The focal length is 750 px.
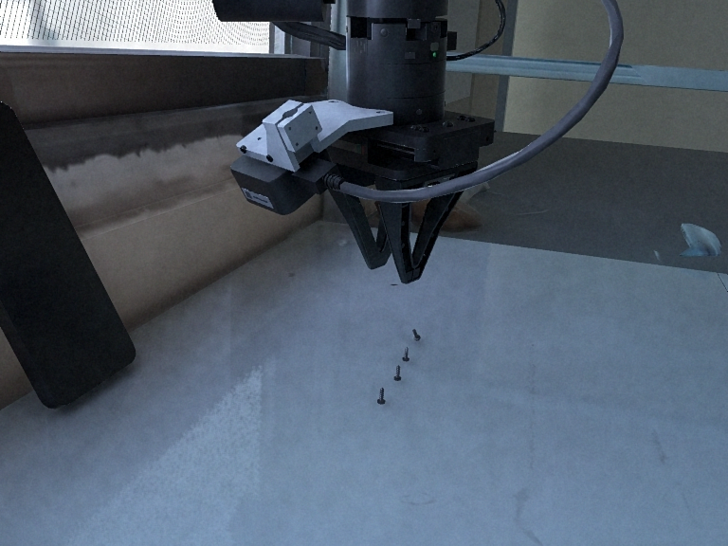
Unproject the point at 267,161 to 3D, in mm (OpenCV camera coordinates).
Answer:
(-50, -58, 390)

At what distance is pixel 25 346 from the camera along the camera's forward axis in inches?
14.16

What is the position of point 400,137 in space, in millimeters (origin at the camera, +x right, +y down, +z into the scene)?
(19, -72, 397)

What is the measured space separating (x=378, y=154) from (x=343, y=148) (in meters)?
0.02

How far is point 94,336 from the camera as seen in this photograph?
403mm

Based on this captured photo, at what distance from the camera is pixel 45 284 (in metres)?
0.39

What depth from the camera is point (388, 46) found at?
0.40 m

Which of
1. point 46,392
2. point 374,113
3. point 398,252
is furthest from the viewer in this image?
point 398,252

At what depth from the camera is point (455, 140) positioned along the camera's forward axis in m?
0.41

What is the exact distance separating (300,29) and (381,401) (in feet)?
0.71

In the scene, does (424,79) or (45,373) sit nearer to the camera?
(45,373)

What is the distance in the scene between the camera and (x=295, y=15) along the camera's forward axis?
1.334 feet

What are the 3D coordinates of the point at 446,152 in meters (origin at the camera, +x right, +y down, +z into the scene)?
(0.045, -0.065, 0.403)

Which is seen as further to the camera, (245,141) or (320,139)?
(245,141)

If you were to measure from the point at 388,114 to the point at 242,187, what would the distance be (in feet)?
0.29

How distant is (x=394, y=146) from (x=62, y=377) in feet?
0.69

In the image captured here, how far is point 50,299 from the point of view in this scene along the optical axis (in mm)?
385

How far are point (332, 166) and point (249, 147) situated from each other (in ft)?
0.17

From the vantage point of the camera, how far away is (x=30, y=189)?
0.40m

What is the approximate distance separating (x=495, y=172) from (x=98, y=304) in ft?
0.76

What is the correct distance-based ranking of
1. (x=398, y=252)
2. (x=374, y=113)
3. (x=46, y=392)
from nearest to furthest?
(x=46, y=392), (x=374, y=113), (x=398, y=252)

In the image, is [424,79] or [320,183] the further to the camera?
[424,79]

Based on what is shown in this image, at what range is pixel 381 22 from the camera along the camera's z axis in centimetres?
40.5
